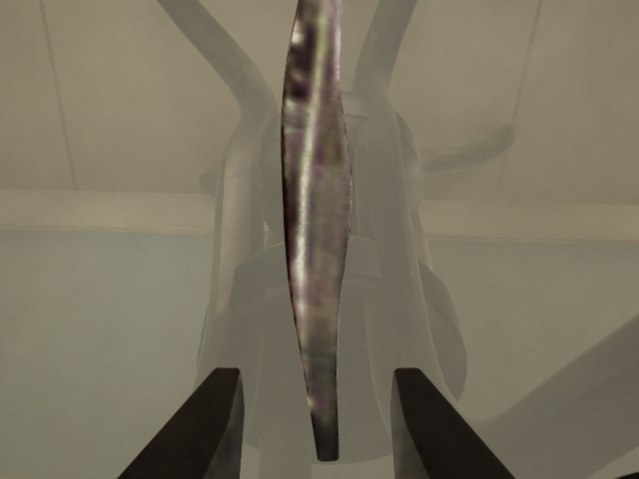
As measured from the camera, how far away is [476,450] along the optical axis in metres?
0.092

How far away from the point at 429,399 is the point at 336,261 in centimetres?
2.6

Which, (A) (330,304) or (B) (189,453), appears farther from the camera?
(A) (330,304)

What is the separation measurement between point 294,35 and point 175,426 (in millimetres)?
53

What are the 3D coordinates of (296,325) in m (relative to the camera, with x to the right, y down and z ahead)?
(-0.004, 0.015, 0.125)

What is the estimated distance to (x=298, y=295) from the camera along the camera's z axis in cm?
12.1

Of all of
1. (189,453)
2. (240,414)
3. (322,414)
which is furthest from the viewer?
(322,414)

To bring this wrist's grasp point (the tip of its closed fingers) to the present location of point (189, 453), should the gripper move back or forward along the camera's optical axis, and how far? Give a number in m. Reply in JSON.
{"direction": "back", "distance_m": 0.025}

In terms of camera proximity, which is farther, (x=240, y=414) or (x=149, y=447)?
(x=240, y=414)

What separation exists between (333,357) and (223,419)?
0.036 meters

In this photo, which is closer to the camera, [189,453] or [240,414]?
[189,453]

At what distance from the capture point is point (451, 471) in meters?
0.087

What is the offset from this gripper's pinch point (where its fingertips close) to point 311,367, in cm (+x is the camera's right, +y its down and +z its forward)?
(-0.1, 0.1, 1.6)

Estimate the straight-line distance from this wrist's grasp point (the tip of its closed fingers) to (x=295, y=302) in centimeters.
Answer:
1.4

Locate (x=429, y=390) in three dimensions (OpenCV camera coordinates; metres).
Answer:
(0.016, 0.022, 0.106)

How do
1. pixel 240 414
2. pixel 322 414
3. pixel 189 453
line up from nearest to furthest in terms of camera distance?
pixel 189 453 → pixel 240 414 → pixel 322 414

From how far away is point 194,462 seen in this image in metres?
0.089

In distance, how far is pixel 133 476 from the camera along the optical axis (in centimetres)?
8.6

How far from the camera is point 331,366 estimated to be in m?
0.132

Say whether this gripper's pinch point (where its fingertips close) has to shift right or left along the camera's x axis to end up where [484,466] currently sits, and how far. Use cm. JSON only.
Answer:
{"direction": "right", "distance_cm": 2.0}

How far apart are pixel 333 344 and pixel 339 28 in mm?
57

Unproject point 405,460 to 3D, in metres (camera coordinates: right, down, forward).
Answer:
(0.012, 0.030, 0.100)

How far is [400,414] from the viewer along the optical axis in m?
0.103

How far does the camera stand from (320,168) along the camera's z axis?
0.347 ft

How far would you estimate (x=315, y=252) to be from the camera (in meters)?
0.115

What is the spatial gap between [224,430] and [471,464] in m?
0.032

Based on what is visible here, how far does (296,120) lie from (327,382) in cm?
5.5
